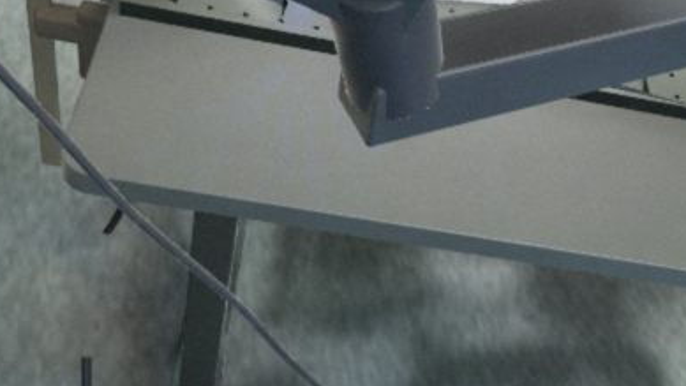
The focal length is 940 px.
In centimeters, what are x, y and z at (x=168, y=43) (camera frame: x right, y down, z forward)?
(-12.0, -10.3, 66.6)

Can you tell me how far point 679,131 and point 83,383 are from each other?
77.8cm

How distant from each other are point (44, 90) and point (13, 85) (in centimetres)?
47.3

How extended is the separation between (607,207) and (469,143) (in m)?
0.104

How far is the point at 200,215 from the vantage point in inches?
42.14

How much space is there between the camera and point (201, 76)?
0.650 meters

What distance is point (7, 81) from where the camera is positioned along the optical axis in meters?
0.328

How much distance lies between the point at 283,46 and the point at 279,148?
10.1 centimetres

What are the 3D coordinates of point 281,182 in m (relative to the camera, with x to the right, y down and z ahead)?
(-0.039, -0.006, 0.600)

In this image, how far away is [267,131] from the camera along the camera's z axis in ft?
2.058

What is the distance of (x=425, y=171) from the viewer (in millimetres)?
629

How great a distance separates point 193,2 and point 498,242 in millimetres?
275

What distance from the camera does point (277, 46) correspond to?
26.93 inches

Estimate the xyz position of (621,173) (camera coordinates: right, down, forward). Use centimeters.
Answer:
(19.9, -1.4, 66.3)

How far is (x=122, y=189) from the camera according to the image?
0.585 metres

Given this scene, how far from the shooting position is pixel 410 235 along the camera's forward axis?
602 mm

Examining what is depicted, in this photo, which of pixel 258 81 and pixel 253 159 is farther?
pixel 258 81

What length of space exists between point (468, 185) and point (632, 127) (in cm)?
15.7

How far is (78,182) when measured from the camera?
23.00 inches
